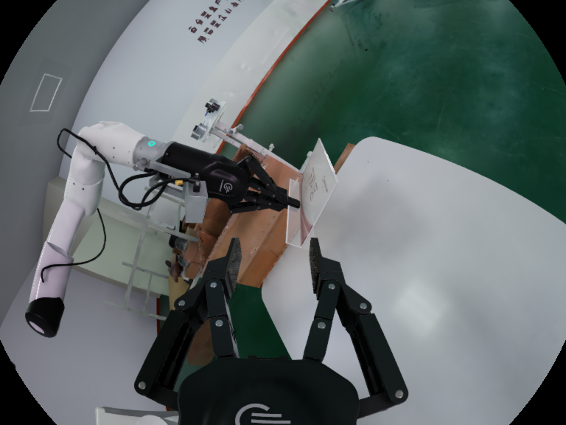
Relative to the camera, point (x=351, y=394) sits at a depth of 6.0 centimeters.
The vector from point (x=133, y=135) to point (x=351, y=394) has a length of 43.1 centimeters.
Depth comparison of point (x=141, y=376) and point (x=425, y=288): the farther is point (x=425, y=288).
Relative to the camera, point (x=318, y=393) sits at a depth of 6.2 centimeters.
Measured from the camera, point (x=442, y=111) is 103.1 centimeters away.
